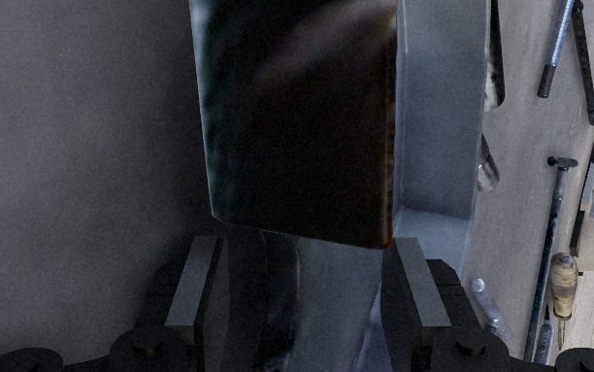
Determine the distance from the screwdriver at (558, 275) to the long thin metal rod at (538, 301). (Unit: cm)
Straight line: 6.9 cm.
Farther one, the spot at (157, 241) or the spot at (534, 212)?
Farther: the spot at (534, 212)
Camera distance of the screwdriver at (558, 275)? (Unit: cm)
Its depth is about 69.5 cm.
